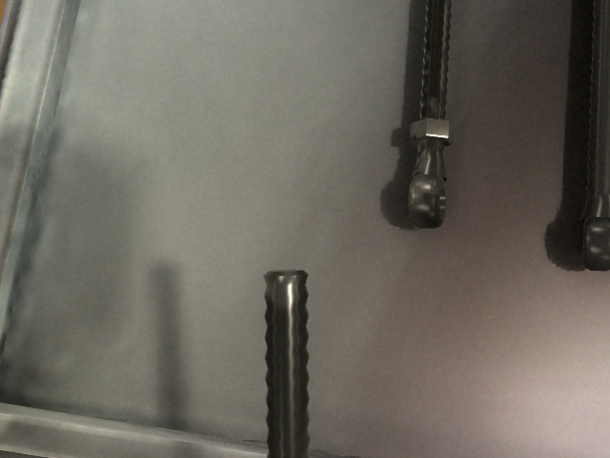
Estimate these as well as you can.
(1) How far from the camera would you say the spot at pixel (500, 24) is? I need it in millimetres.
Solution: 150 millimetres
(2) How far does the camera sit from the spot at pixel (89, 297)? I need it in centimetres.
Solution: 14.2 centimetres
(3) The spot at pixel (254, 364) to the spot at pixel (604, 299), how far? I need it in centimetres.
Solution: 7.5 centimetres
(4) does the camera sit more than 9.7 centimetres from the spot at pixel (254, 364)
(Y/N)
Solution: Y
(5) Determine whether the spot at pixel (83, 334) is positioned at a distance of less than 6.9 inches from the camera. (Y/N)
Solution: Y
